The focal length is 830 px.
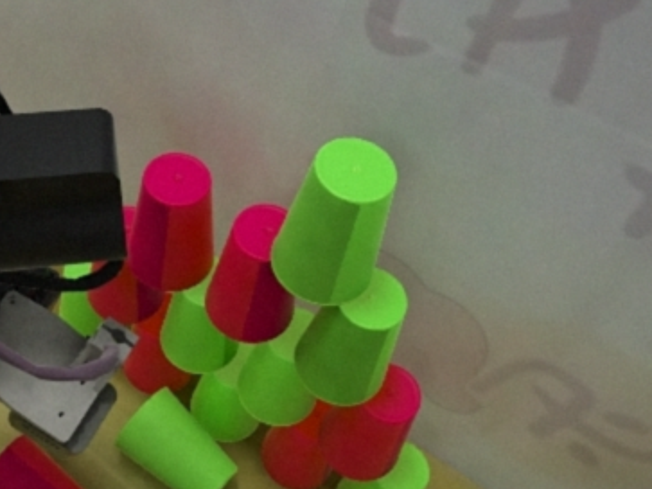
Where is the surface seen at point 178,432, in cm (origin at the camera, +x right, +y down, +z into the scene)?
(-11.0, 14.1, 61.4)

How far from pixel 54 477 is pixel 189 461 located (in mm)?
98

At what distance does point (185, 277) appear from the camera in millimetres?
540

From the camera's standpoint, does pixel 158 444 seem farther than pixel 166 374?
No

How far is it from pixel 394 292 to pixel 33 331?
0.662 ft

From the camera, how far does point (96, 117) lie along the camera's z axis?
34.7 cm

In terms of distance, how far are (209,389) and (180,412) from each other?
28mm

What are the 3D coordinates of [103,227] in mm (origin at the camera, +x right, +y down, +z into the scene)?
(-96, -7, 351)

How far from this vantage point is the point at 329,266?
17.34 inches

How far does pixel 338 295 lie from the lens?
0.46 metres

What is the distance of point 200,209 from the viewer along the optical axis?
1.633 feet

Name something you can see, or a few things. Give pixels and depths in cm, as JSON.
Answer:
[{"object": "green cup", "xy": [352, 200], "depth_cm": 40.4}, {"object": "pink cup", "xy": [248, 308], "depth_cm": 51.0}]

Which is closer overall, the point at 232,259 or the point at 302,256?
the point at 302,256

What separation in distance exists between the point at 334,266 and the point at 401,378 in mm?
139

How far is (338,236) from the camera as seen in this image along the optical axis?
42.3cm

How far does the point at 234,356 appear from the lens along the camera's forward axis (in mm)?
622

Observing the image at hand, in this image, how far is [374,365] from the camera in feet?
1.63

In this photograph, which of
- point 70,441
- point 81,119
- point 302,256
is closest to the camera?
point 81,119
